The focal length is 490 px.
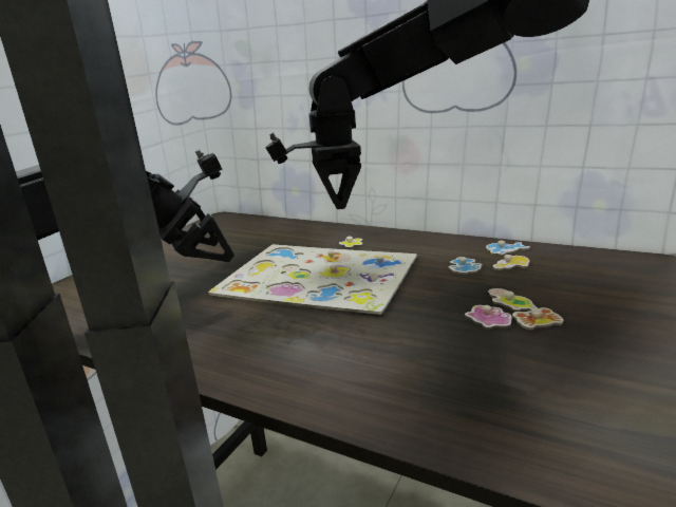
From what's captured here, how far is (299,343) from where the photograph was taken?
0.646 meters

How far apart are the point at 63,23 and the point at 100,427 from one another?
349 millimetres

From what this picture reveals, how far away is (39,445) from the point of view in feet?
1.210

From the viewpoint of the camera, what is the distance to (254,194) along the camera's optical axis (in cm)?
119.9

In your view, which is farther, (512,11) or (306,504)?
(306,504)

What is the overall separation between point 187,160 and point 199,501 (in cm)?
87.0

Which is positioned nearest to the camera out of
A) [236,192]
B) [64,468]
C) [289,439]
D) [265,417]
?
[64,468]

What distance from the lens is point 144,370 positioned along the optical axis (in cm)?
35.4

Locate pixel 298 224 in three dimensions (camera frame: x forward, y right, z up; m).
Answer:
(1.119, -0.091, 0.066)

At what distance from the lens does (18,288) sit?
0.354 m

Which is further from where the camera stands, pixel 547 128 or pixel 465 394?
pixel 547 128

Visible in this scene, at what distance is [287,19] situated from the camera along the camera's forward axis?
3.345 feet

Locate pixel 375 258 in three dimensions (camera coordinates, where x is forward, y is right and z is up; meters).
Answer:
(0.881, 0.068, -0.009)

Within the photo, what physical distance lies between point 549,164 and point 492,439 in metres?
0.577

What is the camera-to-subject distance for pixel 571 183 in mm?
863

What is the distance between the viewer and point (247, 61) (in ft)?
3.557

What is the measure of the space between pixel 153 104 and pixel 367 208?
0.496m
